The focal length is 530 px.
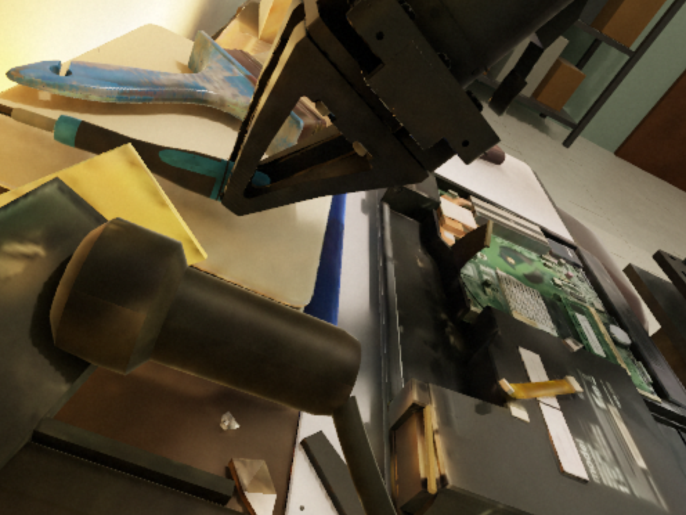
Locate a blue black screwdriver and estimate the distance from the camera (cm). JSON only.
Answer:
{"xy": [195, 172], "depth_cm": 21.6}

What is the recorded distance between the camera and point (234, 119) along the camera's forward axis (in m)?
0.318

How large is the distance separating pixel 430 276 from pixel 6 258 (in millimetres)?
308

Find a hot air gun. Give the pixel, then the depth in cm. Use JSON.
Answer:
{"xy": [130, 277], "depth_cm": 9.0}

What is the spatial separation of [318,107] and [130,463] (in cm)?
13.2

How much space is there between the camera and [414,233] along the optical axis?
1.360 feet

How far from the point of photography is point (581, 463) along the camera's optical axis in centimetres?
25.2

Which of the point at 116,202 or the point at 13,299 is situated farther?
the point at 116,202

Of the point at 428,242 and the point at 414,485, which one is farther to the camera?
the point at 428,242

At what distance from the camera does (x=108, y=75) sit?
25.4 cm

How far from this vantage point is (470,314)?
1.108 feet

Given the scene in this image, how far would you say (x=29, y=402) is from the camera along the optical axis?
0.085 m

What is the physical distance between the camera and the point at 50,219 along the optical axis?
98 mm

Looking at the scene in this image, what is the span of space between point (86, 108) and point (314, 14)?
0.142 meters

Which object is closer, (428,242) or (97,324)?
(97,324)

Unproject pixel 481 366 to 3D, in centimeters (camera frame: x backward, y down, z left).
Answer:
(-29.2, 5.9, -7.5)

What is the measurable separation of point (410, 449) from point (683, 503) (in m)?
0.149

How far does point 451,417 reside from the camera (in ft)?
0.774

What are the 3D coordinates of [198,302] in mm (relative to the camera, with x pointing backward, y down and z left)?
(-97, 8, 27)

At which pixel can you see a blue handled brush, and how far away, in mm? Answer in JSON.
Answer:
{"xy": [223, 82], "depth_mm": 307}
